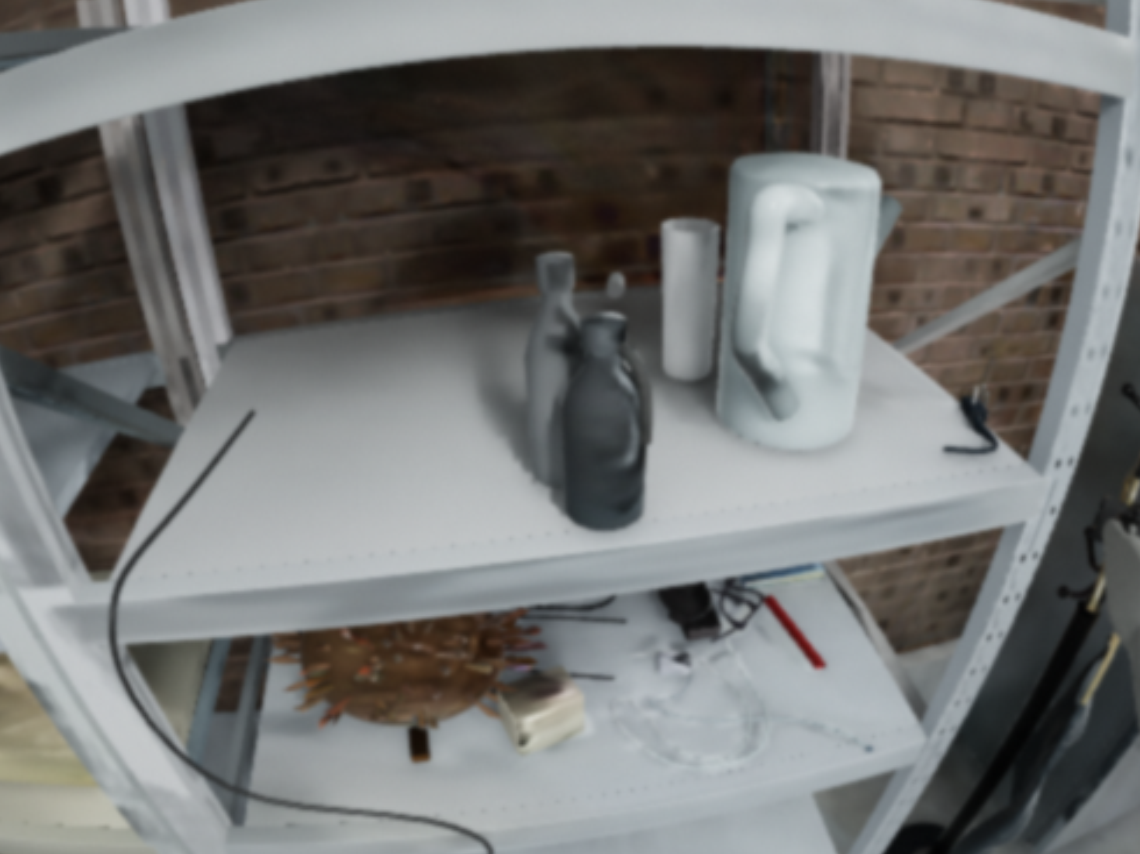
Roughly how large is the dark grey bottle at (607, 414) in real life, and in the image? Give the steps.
Real size ≈ 17.5 cm
Edge pixels: (607, 311), (607, 529)
Apparent size = 529 - 311 = 218 px
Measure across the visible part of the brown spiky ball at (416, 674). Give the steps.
Real size ≈ 32.0 cm
Edge pixels: (288, 687), (537, 662)
Apparent size = √((537 - 288)² + (687 - 662)²) = 250 px
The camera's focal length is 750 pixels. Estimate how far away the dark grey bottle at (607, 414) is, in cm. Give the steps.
Depth = focal length · real size / apparent size = 750 · 17.5 / 218 = 60.2 cm
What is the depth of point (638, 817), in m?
0.827
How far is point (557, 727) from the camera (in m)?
0.889
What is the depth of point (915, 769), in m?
0.866
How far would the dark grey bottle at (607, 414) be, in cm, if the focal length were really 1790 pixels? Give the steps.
Depth = focal length · real size / apparent size = 1790 · 17.5 / 218 = 143.7 cm
